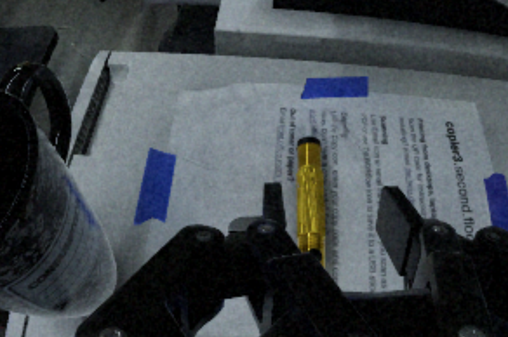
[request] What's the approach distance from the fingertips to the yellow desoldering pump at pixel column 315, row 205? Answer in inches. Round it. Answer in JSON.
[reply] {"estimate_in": 4}
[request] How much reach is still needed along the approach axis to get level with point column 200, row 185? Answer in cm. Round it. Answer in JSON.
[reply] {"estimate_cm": 13}
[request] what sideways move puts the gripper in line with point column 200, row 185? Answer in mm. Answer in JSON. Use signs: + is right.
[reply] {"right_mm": -74}
